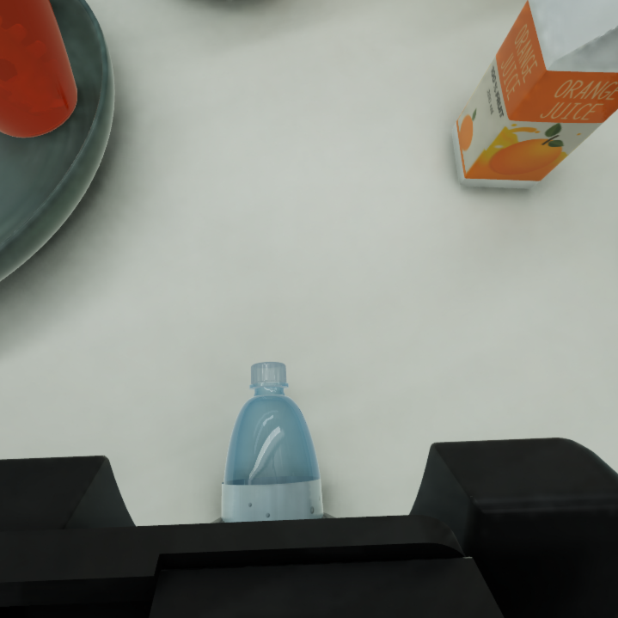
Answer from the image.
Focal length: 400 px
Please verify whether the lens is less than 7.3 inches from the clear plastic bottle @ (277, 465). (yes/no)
Yes
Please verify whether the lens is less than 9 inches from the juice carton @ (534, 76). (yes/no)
Yes
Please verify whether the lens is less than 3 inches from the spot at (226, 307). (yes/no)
No
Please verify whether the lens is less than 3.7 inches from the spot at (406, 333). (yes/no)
No
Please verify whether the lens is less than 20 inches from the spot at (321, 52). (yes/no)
Yes
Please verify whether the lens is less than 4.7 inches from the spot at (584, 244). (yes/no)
No
